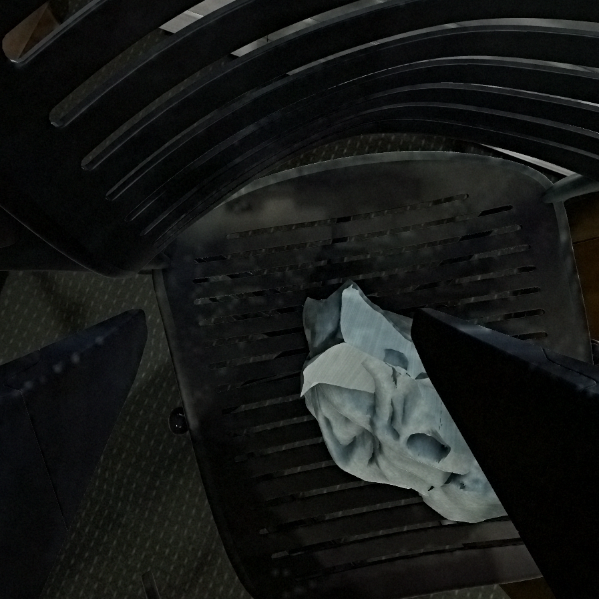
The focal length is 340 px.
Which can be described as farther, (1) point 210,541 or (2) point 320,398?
(1) point 210,541

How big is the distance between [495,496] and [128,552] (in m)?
0.885

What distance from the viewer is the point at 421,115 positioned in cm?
30.9

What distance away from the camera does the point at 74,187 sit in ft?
0.477

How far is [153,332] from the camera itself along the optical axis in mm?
815

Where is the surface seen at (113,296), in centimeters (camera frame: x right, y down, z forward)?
(-48.0, -1.0, 80.7)

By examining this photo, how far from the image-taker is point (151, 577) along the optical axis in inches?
18.69

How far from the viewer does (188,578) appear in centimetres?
79.5

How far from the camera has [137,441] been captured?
79.6 centimetres

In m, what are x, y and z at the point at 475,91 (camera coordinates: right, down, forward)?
(0.129, -0.158, 0.270)

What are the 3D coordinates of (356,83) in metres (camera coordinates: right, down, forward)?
(0.036, -0.146, 0.229)

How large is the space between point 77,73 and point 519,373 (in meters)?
0.164

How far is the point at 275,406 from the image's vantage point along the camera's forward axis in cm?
39.9

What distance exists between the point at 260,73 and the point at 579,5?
0.588ft

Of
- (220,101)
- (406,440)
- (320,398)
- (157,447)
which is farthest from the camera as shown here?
(157,447)

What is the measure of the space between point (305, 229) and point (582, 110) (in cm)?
25.6

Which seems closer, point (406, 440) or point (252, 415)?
point (406, 440)

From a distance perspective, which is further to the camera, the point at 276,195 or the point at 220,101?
the point at 276,195

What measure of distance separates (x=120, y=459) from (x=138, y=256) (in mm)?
756

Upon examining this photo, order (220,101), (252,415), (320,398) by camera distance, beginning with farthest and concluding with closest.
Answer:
1. (252,415)
2. (320,398)
3. (220,101)

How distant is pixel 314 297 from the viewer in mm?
430

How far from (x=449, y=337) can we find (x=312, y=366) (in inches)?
6.44

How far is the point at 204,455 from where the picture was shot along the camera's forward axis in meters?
0.360
